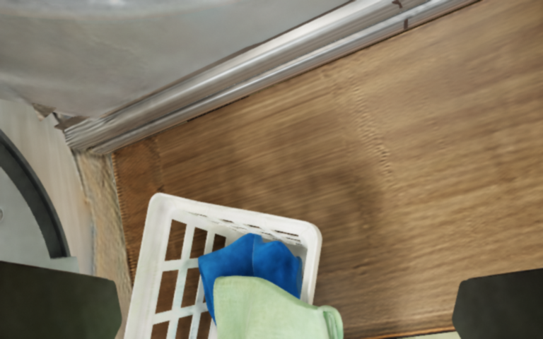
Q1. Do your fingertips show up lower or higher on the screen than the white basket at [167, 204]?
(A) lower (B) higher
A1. A

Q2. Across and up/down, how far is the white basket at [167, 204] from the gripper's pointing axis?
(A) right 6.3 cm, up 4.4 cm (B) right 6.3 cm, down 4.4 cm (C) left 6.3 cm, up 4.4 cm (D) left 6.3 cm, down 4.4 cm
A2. D

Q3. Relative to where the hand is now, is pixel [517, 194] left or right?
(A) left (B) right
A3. B

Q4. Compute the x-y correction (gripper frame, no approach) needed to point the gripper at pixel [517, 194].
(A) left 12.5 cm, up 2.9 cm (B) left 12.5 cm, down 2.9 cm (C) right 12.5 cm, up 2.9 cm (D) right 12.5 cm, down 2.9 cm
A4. D

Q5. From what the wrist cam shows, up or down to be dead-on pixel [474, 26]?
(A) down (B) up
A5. B

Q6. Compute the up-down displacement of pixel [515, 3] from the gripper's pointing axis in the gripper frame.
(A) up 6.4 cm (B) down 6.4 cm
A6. A

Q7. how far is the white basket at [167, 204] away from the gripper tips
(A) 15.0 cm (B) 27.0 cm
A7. A

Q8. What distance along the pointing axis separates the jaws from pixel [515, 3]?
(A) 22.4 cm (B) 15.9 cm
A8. B

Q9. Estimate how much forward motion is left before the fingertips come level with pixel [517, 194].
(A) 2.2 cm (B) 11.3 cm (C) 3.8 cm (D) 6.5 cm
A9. B

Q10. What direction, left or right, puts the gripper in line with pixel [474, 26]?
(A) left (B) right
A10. B

